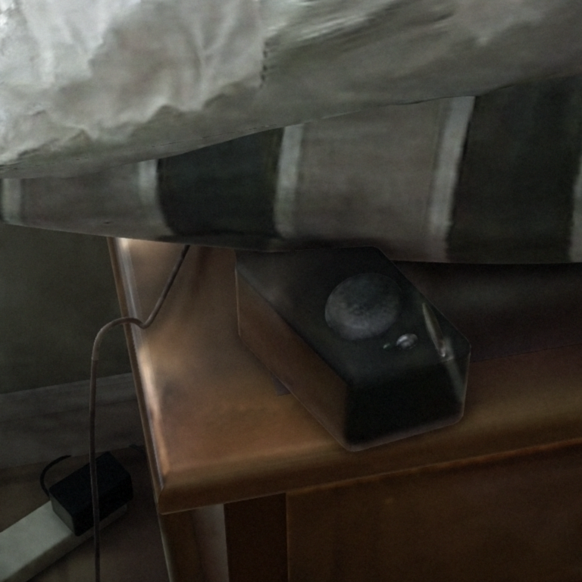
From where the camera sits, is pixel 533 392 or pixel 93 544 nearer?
pixel 533 392

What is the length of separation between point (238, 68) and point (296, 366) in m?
0.216

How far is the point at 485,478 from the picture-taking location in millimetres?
1263

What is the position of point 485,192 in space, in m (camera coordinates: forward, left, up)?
(1.153, -0.118, 0.060)

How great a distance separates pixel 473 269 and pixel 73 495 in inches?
26.74

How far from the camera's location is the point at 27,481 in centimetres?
188.2

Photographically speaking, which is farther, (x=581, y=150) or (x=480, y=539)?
(x=480, y=539)

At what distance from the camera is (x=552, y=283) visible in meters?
1.221

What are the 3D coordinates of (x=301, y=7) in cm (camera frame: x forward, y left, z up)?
(101.1, -0.5, 15.1)

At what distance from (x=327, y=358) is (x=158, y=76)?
0.674 ft

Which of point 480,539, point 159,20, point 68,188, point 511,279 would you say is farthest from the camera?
point 480,539

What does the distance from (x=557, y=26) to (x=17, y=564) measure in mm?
941

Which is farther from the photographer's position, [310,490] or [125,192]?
[310,490]

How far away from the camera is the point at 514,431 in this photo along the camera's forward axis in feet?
3.791

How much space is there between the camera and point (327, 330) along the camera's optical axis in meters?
1.108

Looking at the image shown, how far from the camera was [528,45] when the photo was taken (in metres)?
1.040

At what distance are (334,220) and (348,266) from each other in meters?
0.030

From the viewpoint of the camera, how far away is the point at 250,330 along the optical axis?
1171 mm

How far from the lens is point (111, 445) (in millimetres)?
1898

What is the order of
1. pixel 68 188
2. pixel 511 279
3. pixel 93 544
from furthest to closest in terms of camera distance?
pixel 93 544
pixel 511 279
pixel 68 188

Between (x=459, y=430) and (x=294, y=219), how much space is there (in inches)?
6.42

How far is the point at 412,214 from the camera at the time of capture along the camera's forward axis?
1151 mm

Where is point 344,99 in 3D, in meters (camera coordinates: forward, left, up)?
(1.023, -0.029, 0.103)
